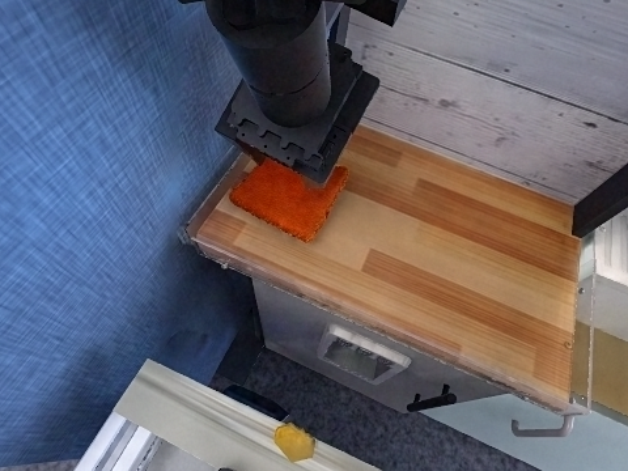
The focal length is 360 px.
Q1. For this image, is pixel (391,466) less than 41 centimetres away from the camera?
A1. nope

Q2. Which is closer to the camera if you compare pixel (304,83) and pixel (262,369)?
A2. pixel (304,83)

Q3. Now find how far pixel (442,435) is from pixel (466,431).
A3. Roughly 6.7 centimetres in a straight line.

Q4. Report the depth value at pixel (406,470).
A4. Its depth is about 74.2 centimetres.

